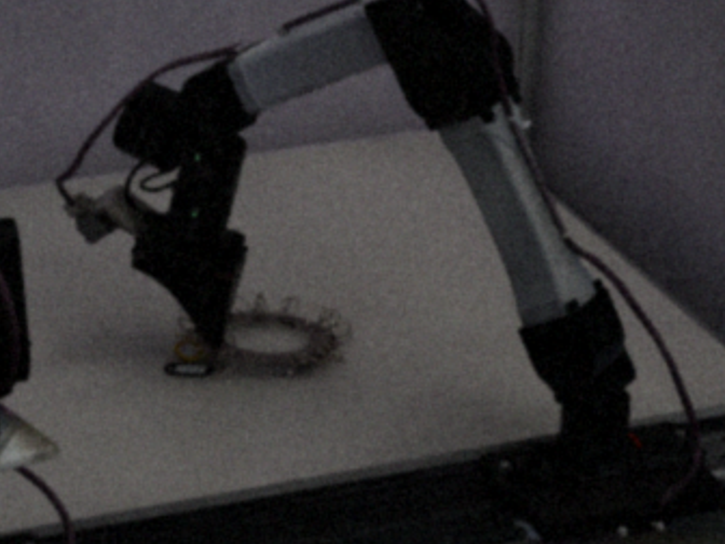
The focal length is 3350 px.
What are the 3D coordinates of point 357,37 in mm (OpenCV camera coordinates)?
(-5, -205, 2934)

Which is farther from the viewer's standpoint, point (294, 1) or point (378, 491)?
point (294, 1)

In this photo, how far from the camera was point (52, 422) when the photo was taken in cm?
308.2

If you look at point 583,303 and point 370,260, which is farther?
point 370,260

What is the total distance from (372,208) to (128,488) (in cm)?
66.6

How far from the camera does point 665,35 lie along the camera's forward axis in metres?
3.43

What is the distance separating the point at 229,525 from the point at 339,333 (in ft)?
1.28

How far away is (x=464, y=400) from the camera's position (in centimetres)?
313.9

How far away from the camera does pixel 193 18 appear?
3.58m

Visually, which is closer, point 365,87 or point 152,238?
point 152,238

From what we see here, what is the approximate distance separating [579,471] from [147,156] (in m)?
0.50

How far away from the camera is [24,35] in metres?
3.51

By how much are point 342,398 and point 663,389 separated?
0.30 meters

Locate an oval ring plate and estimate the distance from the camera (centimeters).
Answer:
[324, 344], 322.4 centimeters

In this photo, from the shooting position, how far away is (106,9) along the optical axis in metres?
3.54

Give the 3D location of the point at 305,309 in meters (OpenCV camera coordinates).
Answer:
(-0.056, 0.037, 3.285)

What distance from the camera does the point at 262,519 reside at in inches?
115.41

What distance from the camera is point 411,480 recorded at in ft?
9.98
